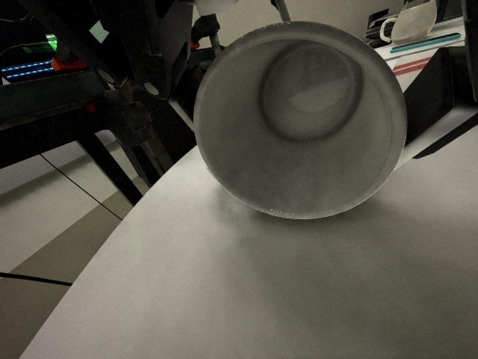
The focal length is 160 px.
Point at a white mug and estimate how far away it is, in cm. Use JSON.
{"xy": [273, 114], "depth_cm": 14.7}
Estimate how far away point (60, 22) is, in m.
0.047
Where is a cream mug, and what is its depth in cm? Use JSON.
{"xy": [413, 25], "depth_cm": 57.6}
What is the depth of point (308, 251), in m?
0.080
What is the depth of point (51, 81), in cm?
16.4
